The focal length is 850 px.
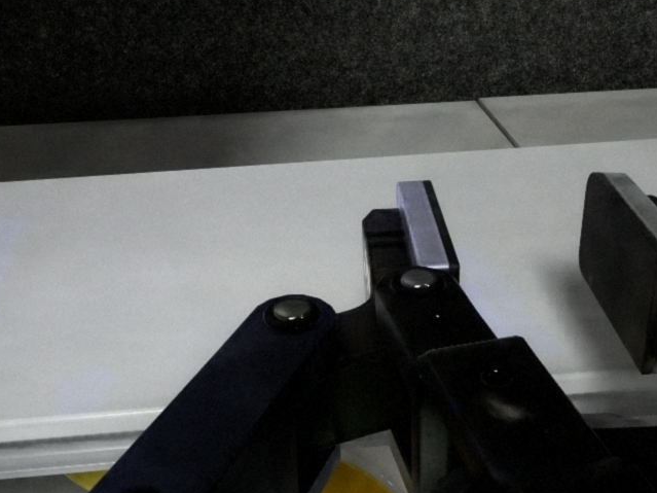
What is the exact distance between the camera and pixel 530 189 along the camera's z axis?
0.268 m

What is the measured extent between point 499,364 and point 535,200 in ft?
0.571

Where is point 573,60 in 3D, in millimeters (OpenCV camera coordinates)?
(287, -218, 991)

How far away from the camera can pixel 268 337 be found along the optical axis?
0.112 metres

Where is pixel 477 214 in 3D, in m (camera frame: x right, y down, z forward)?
(0.044, -0.009, 0.253)

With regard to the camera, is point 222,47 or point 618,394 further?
point 222,47

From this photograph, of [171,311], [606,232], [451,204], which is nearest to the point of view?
[606,232]

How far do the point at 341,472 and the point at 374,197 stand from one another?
10.8cm

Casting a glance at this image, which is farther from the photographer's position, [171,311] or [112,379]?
[171,311]

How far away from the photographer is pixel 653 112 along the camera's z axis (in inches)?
31.31

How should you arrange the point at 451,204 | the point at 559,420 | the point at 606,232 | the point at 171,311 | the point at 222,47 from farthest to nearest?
the point at 222,47
the point at 451,204
the point at 171,311
the point at 606,232
the point at 559,420

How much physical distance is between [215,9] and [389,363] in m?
0.883

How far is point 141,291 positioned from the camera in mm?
219

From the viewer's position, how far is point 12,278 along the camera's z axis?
9.05 inches

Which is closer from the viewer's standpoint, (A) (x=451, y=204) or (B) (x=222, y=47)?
(A) (x=451, y=204)

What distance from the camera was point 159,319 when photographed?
205 mm

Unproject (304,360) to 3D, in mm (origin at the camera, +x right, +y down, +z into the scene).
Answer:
(-3, 14, 107)

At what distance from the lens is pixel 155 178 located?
29.5 centimetres

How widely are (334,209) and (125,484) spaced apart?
0.179 meters

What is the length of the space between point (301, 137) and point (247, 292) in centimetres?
57.2

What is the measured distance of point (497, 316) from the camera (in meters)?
0.198

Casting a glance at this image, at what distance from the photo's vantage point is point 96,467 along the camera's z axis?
0.183 m

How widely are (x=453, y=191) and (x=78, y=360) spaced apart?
13.1cm
